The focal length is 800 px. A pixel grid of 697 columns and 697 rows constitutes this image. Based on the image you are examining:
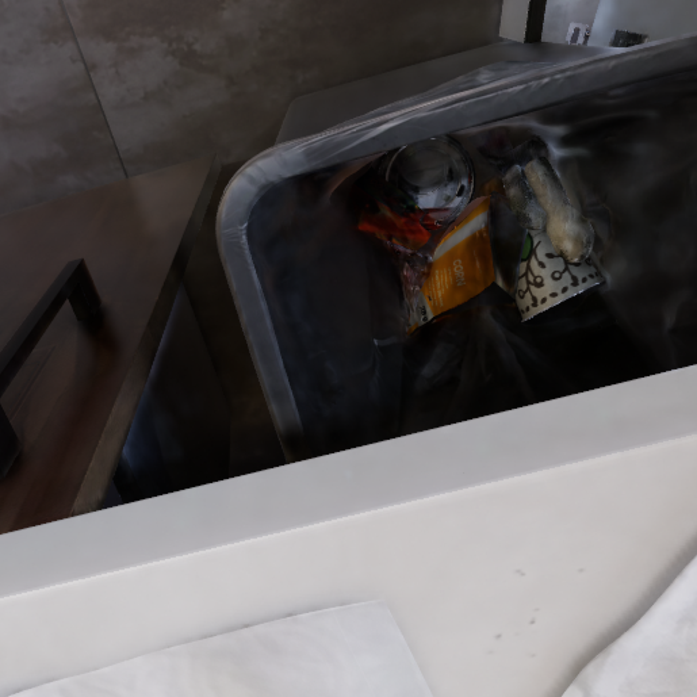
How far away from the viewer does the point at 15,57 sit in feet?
3.239

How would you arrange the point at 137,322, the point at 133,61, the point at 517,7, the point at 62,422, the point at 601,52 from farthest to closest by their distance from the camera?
the point at 133,61 → the point at 517,7 → the point at 601,52 → the point at 137,322 → the point at 62,422

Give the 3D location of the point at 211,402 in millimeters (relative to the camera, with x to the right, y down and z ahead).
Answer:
(-188, 75, 1087)

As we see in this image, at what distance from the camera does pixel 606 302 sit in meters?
0.748

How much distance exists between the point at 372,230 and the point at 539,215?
152 mm

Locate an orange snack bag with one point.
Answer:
(471, 245)

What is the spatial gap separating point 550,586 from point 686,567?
0.044m

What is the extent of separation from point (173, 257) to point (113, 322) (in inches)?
4.45

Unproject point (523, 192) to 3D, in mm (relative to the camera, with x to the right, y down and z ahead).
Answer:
(154, -137, 716)

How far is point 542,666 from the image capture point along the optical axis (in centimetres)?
28.8

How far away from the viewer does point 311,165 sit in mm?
522

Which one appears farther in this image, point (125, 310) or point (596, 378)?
point (596, 378)

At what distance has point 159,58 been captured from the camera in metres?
1.000

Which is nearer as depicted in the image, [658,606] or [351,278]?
[658,606]

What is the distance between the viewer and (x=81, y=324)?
1.726ft

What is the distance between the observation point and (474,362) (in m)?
0.775

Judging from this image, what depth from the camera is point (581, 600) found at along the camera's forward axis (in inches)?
10.86

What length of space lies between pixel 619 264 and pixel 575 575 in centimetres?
50.1
